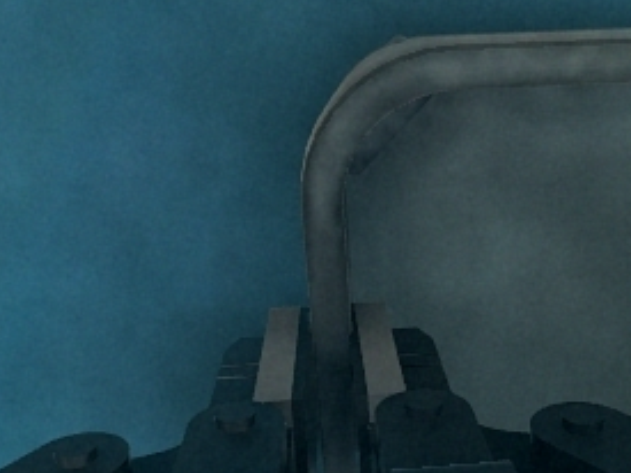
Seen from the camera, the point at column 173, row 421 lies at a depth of 19 centimeters.
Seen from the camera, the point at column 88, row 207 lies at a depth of 18 centimeters.
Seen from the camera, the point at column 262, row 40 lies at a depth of 16 centimeters.
